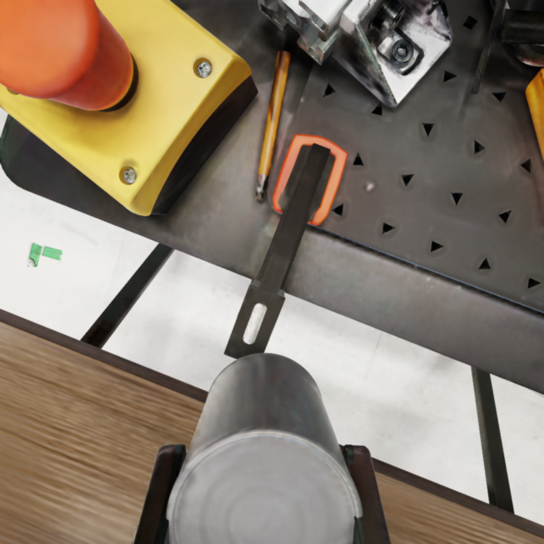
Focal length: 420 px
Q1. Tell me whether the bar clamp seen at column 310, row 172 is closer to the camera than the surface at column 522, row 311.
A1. yes

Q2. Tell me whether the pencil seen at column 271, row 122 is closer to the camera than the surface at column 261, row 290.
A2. no

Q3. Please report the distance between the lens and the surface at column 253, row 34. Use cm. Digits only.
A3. 21.2

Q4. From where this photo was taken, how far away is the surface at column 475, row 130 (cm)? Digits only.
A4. 20.1

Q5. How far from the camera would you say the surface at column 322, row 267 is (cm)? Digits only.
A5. 22.1

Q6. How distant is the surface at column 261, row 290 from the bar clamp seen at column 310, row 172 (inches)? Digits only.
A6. 2.2

